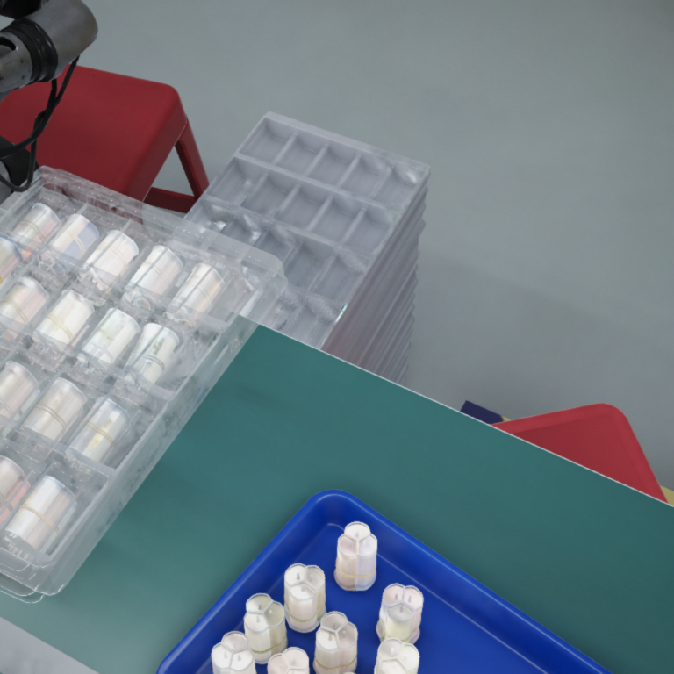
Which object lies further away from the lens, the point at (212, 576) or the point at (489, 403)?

point at (489, 403)

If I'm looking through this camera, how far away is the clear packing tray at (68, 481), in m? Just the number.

0.98

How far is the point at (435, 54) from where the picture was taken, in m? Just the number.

2.65

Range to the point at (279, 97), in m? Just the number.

2.55

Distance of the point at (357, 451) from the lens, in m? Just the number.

1.10

